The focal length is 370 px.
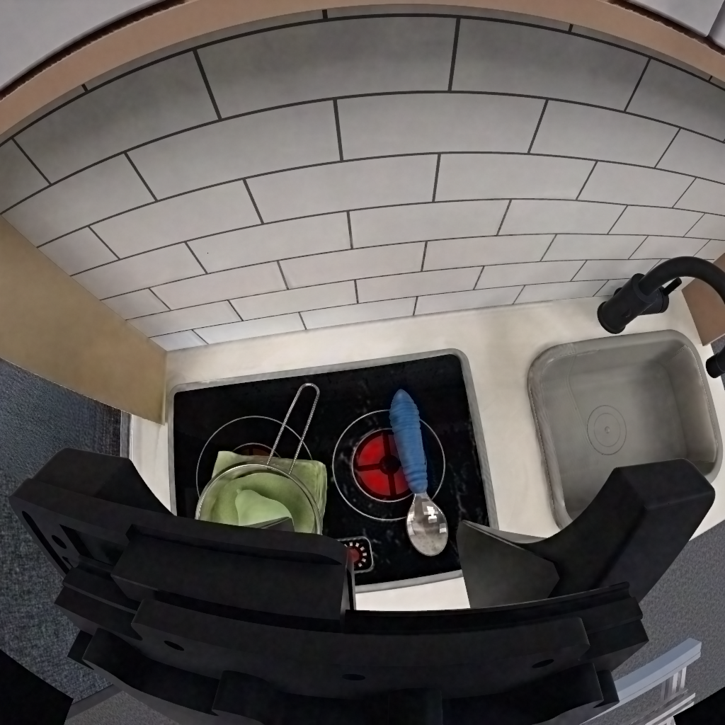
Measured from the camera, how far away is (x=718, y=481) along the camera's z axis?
0.842ft

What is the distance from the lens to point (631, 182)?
0.175m

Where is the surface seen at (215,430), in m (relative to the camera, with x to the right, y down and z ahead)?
(-0.126, 0.058, 0.299)

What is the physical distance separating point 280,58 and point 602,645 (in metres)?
0.175

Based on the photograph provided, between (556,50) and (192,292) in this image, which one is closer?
(556,50)

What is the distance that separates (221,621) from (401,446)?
0.825 ft

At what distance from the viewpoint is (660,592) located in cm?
74.6

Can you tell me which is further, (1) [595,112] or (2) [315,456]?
(2) [315,456]

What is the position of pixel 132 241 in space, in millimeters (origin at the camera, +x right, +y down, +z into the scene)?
(-135, -71, 183)

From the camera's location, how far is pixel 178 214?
17.3 centimetres

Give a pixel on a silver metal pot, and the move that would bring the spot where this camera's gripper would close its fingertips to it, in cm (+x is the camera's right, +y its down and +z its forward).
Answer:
(202,503), offset (-12.5, 3.2, 9.7)

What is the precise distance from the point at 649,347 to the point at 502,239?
0.241m

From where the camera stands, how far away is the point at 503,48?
0.340 feet

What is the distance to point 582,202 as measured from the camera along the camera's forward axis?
0.196 m

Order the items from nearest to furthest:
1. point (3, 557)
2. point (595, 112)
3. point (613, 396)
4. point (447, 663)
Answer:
1. point (447, 663)
2. point (595, 112)
3. point (3, 557)
4. point (613, 396)

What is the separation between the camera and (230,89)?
0.113 metres

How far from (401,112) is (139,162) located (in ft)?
0.397

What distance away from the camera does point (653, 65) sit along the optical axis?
9.5 centimetres
